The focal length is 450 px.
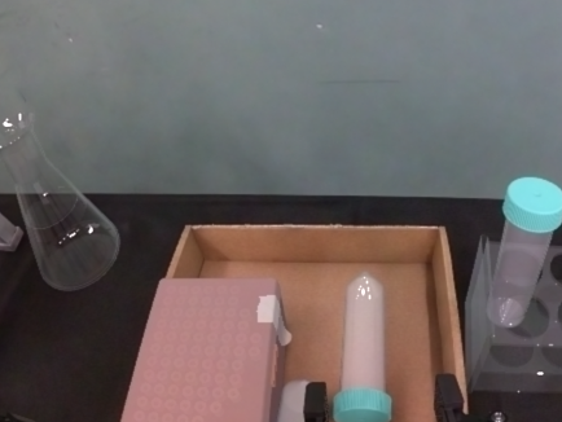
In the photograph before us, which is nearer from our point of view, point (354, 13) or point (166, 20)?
point (354, 13)

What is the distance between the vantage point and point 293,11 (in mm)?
572

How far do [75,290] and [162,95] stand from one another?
0.416 metres

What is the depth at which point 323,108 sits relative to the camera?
0.674 metres

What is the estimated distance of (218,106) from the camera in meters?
0.707

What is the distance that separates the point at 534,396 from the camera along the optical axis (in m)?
0.248

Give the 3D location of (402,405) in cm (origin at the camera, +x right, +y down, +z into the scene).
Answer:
(7.5, 12.5, 26.4)

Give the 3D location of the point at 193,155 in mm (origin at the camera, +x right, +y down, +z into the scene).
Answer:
(-155, -96, 791)

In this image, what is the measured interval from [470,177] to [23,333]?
0.674 meters

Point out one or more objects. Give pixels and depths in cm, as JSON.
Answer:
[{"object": "pink pipette tip box", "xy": [205, 376], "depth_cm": 24.3}]

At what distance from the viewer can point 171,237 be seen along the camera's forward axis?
41.3 centimetres

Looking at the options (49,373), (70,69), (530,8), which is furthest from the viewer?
(70,69)

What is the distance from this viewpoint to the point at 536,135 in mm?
624

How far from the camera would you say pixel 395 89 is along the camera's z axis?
627mm

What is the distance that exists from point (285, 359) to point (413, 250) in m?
0.129

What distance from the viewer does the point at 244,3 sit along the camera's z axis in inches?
22.65

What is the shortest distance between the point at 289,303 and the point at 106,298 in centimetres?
16.1
